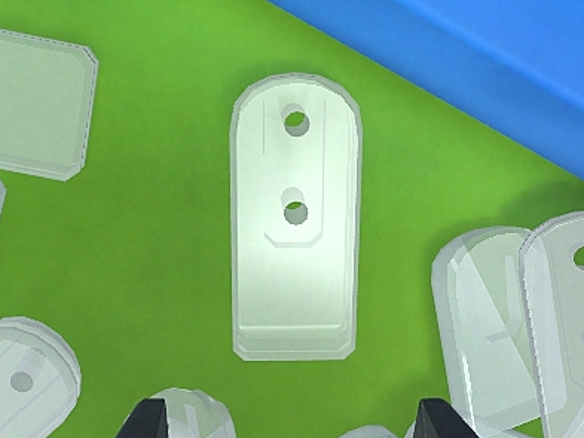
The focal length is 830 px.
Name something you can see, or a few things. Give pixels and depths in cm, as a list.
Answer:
- translucent housing [277,311]: 14.0 cm

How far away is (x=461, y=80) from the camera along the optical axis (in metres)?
0.129

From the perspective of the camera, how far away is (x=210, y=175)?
144 mm

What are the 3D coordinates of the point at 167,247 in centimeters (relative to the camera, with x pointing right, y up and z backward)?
(-2.2, -0.5, -14.7)

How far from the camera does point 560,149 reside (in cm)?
13.7

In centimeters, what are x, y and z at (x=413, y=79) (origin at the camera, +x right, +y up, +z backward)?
(2.0, 2.3, -13.9)

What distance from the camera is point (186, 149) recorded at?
0.467 feet

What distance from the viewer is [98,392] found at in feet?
0.503

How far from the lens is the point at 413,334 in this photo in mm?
154

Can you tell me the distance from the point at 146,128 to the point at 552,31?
2.59 inches

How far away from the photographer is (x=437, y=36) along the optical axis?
0.380 ft

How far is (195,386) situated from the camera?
15.4 centimetres

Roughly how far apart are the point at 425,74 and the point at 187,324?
6.0 cm
